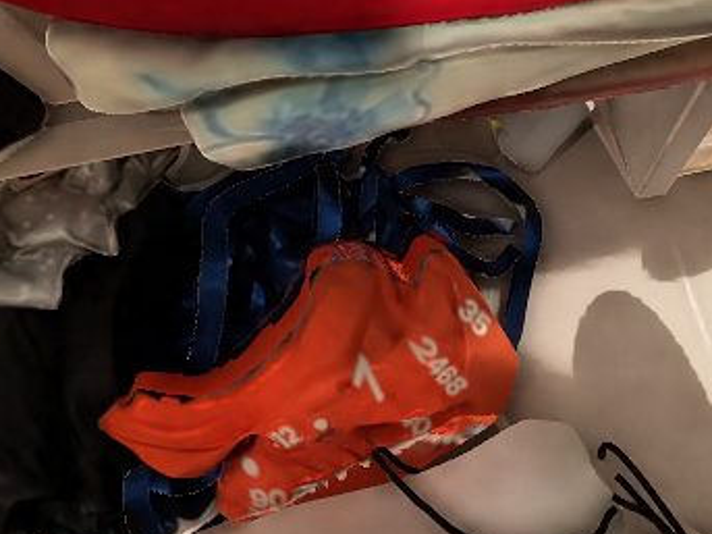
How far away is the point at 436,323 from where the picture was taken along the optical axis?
0.194m

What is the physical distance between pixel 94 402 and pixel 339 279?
0.107 metres

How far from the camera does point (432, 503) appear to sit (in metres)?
0.174

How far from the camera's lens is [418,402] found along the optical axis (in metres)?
0.190

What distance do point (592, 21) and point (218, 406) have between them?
0.623ft

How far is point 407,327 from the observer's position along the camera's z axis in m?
0.197

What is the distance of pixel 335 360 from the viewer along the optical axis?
19.8cm

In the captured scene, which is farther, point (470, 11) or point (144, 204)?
point (144, 204)

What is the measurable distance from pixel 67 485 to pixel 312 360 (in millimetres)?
119

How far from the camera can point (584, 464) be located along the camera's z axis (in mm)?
161

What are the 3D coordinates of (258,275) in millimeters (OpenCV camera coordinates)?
(-43, 4, 254)

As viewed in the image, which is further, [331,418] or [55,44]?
[331,418]

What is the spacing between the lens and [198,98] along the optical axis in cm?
11.6

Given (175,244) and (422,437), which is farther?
(175,244)

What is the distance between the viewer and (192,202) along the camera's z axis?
0.913ft

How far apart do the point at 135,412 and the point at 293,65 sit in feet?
0.543

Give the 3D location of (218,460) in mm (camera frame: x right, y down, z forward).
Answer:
(-52, 79, 216)
